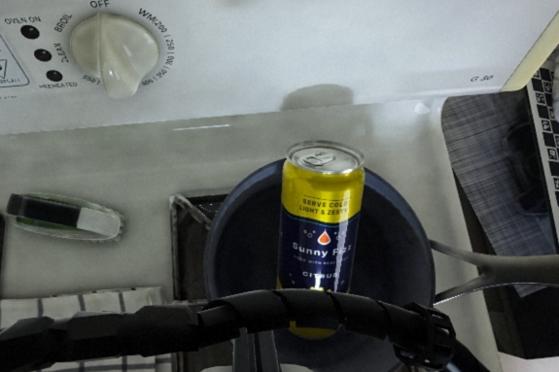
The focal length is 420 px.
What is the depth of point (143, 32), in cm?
24.1
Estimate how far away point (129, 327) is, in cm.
9.3
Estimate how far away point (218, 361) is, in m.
0.41
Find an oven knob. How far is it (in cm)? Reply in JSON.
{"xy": [104, 53], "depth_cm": 23.1}
